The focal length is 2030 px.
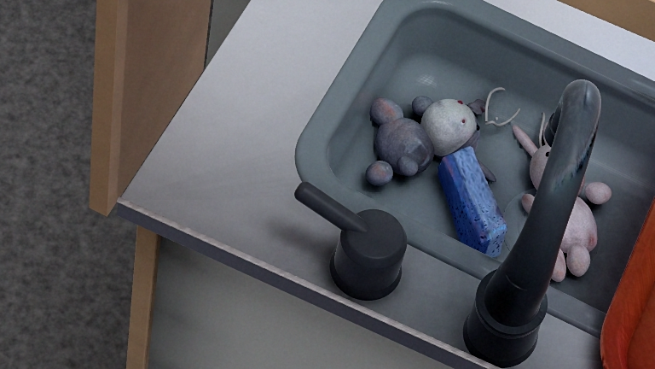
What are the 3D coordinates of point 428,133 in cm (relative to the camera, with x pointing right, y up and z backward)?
(6.3, 3.2, -126.1)

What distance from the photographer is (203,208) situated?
117.4 centimetres

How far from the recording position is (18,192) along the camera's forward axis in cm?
201.3

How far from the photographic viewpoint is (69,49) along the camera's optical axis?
6.911 feet

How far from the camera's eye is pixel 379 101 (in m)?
1.274

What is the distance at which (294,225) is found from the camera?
1176 mm

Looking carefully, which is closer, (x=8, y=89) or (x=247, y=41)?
(x=247, y=41)

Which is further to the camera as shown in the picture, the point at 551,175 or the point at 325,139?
the point at 325,139

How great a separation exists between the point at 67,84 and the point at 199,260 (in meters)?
0.860

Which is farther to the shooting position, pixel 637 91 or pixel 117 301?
pixel 117 301

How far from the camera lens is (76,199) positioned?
6.616ft

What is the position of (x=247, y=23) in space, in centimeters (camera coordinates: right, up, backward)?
(-4.9, 9.9, -124.5)

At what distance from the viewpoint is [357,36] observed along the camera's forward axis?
1250 mm

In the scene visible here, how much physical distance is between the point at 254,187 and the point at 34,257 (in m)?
0.832

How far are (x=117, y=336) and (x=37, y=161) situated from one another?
0.210 m

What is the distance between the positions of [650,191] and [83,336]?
799 mm

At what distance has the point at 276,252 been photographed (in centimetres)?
116.6
